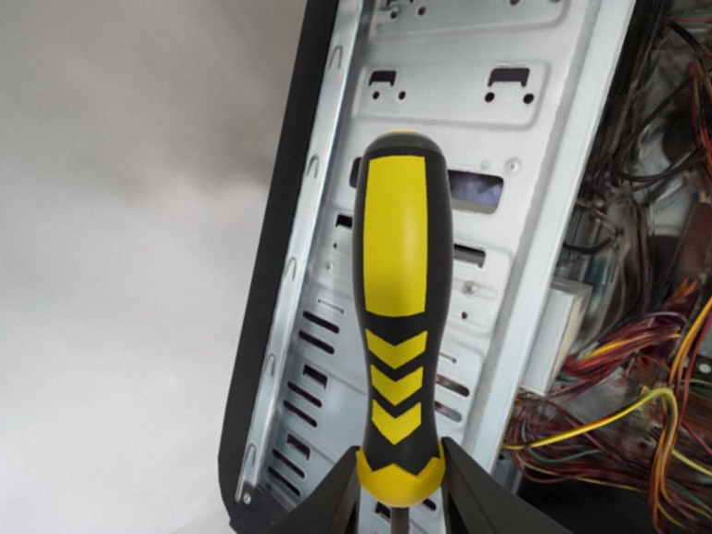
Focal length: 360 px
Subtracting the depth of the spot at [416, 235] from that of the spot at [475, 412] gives five centimetres.
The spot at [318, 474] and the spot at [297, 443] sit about six centimetres from each other.
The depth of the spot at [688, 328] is twenty centimetres.
